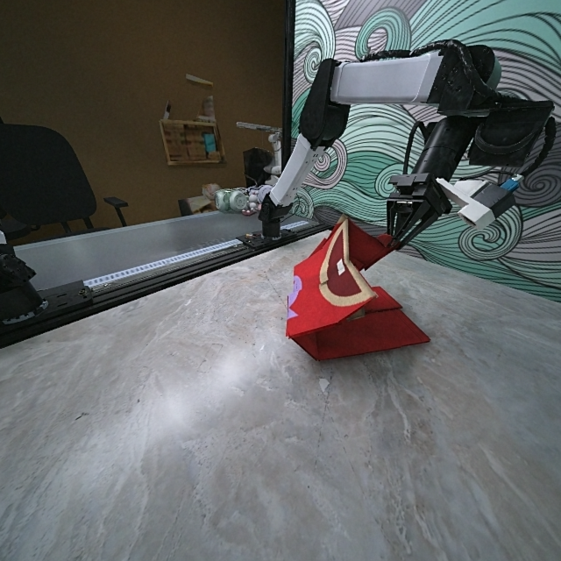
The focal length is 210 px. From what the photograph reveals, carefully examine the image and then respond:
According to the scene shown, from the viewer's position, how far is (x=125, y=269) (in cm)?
56.3

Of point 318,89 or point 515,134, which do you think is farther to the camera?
point 318,89

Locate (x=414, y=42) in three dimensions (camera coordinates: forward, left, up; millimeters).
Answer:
(548, -341, 608)

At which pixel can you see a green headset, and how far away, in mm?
[239, 204], 1016 mm

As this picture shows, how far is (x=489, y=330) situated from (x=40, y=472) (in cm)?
67.3

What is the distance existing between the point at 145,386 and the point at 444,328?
516 millimetres

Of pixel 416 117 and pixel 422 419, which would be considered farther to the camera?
pixel 416 117

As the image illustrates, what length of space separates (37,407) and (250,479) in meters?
0.287

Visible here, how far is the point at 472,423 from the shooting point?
0.267 metres

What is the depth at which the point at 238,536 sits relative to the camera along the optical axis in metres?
0.187

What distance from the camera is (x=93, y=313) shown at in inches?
17.62

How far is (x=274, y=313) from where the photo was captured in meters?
0.433

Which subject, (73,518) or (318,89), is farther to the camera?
(318,89)

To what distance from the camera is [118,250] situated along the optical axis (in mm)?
661

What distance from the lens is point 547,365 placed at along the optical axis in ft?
1.117

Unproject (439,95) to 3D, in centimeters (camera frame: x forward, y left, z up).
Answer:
(30.5, -22.6, 26.3)

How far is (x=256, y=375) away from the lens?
31.6cm

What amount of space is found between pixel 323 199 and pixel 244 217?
353 mm
